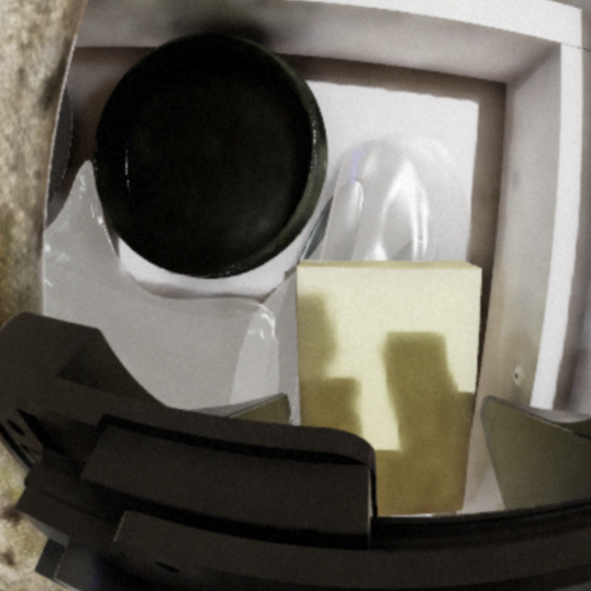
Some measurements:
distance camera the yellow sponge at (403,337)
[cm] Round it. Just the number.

15

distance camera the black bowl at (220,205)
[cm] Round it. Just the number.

17

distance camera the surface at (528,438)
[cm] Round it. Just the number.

10

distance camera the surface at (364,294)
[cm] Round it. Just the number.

15

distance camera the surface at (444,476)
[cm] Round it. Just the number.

16

